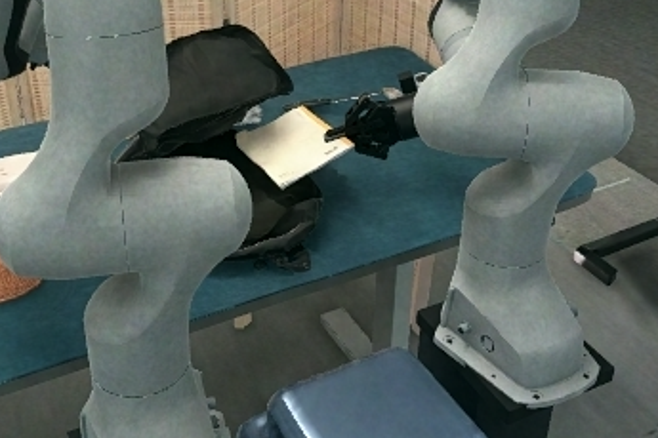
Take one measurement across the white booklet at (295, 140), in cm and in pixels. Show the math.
Physical size ≈ 14.7 cm
Edge pixels: (255, 163), (327, 123)
Apparent size = √((327 − 255)² + (163 − 123)²) = 82 px
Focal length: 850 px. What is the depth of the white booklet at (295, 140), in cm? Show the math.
Depth = focal length × physical size ÷ apparent size = 850 × 14.7 ÷ 82 = 152.4 cm
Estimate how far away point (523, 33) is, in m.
0.960
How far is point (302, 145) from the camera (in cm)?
147.4
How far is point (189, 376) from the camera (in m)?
0.937
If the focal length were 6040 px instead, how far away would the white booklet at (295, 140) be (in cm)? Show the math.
Depth = focal length × physical size ÷ apparent size = 6040 × 14.7 ÷ 82 = 1082.8 cm
